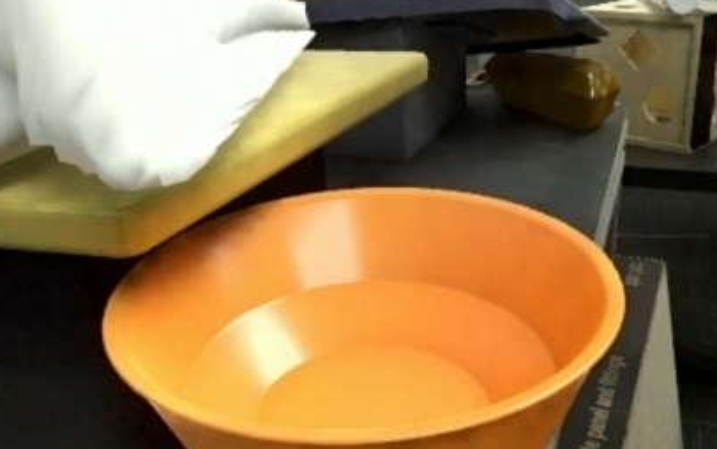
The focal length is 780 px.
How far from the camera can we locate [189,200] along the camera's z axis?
27.6 cm

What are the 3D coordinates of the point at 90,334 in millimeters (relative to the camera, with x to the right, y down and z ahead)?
(-106, 44, 316)

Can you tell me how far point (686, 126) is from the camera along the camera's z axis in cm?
79.2

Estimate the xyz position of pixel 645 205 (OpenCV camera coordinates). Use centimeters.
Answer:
(99.4, -6.5, 264.2)

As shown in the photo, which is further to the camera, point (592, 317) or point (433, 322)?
point (433, 322)

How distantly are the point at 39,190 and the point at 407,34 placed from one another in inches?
12.77

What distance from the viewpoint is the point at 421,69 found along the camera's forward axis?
1.505 ft

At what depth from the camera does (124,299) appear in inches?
10.63

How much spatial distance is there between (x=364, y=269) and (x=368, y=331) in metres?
0.031

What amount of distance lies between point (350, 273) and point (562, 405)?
0.143 meters

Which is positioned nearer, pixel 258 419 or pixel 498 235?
pixel 258 419

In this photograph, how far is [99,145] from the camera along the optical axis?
0.214 metres

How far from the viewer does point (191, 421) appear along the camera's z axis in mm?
199

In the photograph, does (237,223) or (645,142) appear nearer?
(237,223)

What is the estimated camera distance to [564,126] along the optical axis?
63.2 cm

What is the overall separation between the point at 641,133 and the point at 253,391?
667 mm

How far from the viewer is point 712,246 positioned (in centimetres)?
230.1
